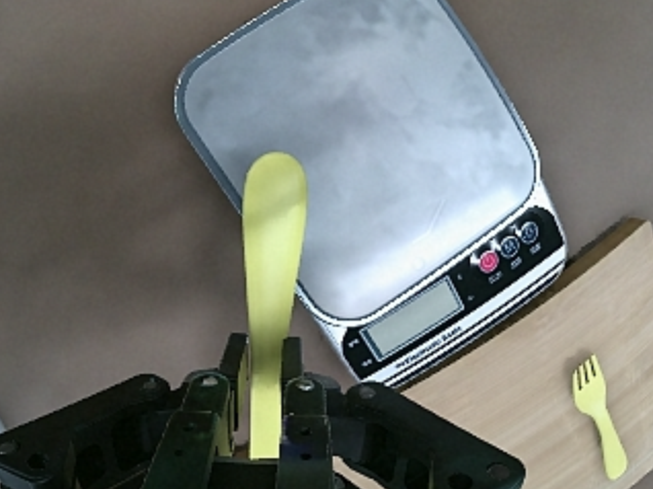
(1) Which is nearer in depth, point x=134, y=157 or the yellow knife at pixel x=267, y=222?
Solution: yellow knife at pixel x=267, y=222
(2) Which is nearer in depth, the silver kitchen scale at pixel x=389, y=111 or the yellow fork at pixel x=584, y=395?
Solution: silver kitchen scale
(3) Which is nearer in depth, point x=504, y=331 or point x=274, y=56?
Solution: point x=274, y=56
